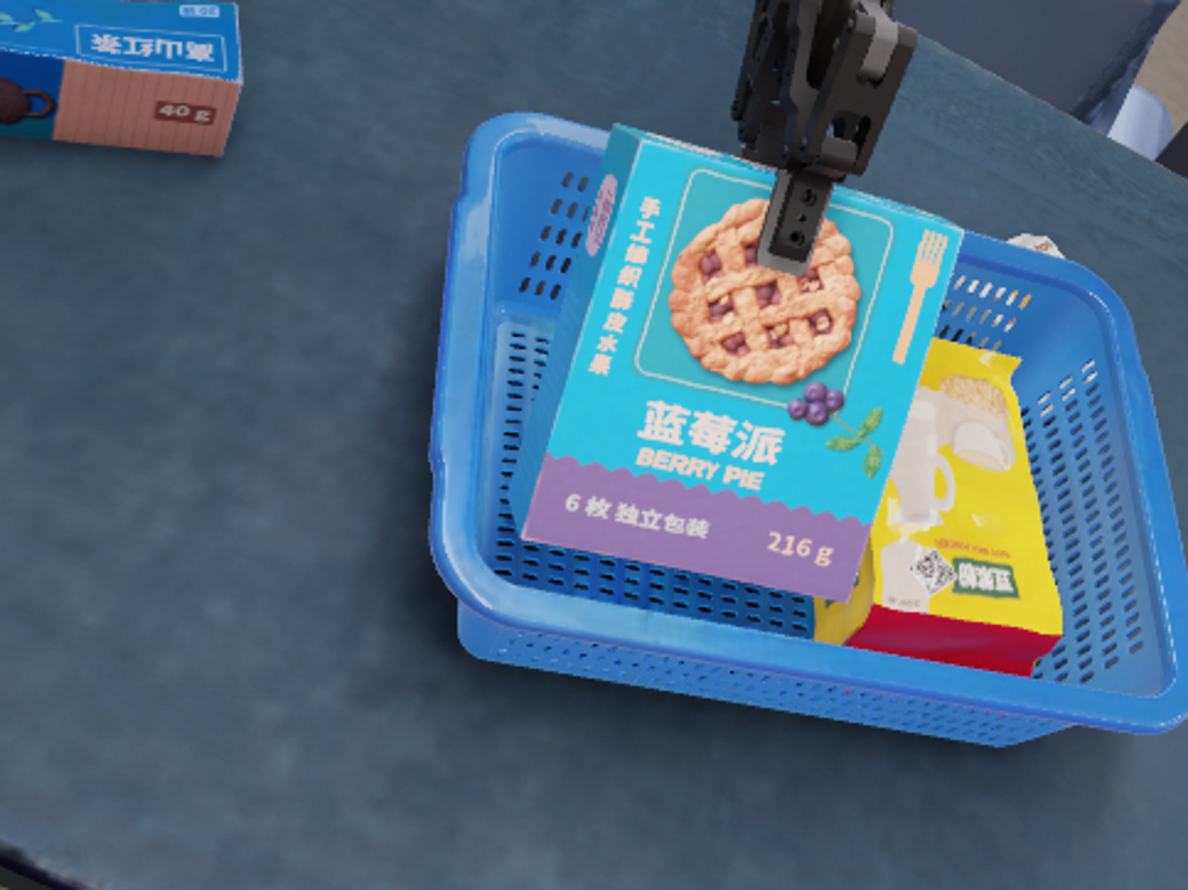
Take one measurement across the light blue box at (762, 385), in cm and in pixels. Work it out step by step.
Physical size ≈ 14.5 cm
Edge pixels: (556, 327), (905, 426)
Size in pixels = √((905 − 556)² + (426 − 327)²) = 363 px
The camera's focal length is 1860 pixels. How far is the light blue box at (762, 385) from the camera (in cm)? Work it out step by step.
Distance from the camera = focal length × physical size ÷ size in pixels = 1860 × 14.5 ÷ 363 = 74.3 cm
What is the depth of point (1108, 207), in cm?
116.8
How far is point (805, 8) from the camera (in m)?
0.702
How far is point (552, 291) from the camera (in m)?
0.933
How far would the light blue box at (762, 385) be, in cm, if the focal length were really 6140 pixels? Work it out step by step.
Distance from the camera = focal length × physical size ÷ size in pixels = 6140 × 14.5 ÷ 363 = 245.3 cm
